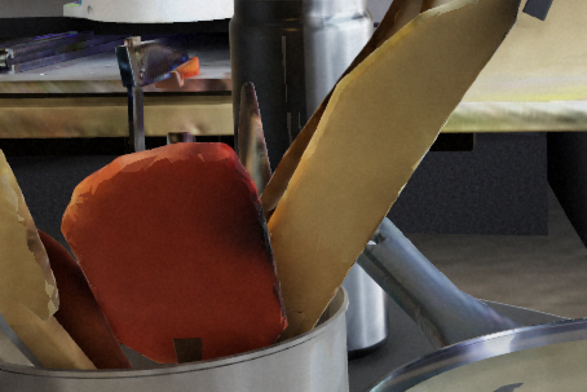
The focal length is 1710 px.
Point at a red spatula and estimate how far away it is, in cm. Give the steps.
Pixel: (138, 233)
Endpoints: (85, 277), (268, 233)
Size in the image = sqrt((268 - 85)^2 + (277 - 233)^2) = 188 px
Actual size: about 5.4 cm
Depth = focal length * actual size / size in the image = 1710 * 5.4 / 188 = 49.1 cm
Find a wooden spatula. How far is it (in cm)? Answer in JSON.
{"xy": [320, 219], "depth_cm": 50.6}
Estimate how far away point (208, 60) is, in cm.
139.9
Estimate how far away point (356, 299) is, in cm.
96.8
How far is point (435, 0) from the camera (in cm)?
51.9
